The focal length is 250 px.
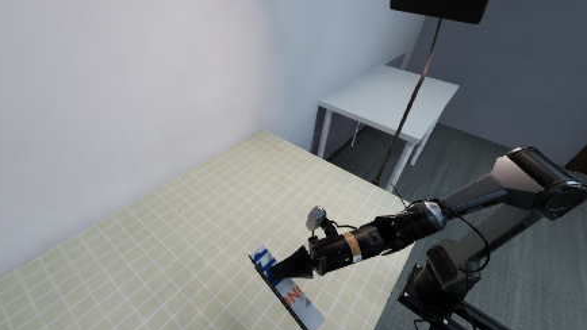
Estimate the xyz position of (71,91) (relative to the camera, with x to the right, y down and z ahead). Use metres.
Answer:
(-0.510, -0.169, 0.536)

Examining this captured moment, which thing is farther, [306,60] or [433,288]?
[306,60]

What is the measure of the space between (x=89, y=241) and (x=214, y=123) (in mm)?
538

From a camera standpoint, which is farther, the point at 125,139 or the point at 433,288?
the point at 125,139

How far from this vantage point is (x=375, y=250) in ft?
1.578

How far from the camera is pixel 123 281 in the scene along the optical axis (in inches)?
24.09

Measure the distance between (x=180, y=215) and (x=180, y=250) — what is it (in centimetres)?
12.7

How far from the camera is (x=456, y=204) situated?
17.86 inches

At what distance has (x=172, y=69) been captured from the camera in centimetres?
71.2

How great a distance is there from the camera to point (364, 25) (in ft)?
5.301

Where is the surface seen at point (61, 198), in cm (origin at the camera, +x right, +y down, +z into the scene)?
(-61.2, 8.7, 61.8)

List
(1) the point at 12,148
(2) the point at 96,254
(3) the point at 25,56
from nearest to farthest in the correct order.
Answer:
(3) the point at 25,56, (1) the point at 12,148, (2) the point at 96,254

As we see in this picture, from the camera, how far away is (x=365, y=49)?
1810 millimetres

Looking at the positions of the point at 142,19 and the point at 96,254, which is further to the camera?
the point at 96,254

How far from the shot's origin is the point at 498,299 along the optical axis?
1.520 metres

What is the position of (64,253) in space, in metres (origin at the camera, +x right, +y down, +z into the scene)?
(-0.628, 0.241, 0.643)

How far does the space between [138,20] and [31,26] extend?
20.8 cm

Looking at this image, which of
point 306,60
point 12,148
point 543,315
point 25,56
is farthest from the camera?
point 543,315

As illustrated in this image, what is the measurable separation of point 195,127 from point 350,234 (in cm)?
65.9

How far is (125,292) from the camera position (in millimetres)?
594

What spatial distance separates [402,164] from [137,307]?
1367 millimetres

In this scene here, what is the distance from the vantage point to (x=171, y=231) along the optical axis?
737 millimetres

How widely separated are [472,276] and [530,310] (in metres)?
1.413
